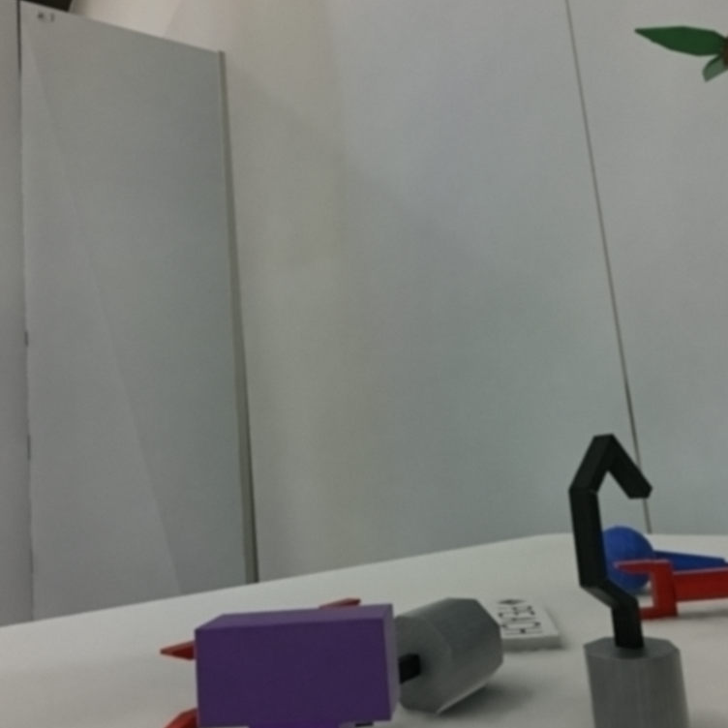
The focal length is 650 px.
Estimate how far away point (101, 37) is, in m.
1.361
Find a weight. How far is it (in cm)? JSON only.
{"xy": [653, 704], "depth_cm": 14.6}
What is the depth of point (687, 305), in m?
0.584
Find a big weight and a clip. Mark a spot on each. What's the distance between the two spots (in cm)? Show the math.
Big weight: pixel (443, 632), depth ~ 18.8 cm
Clip: pixel (289, 683), depth ~ 11.1 cm
Difference across the image ~ 3.7 cm
Depth difference = 18.8 - 11.1 = 7.7 cm
Total distance = sqrt(difference across the image**2 + depth difference**2) = sqrt(3.7**2 + 7.7**2) = 8.5 cm
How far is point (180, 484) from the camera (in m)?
1.275
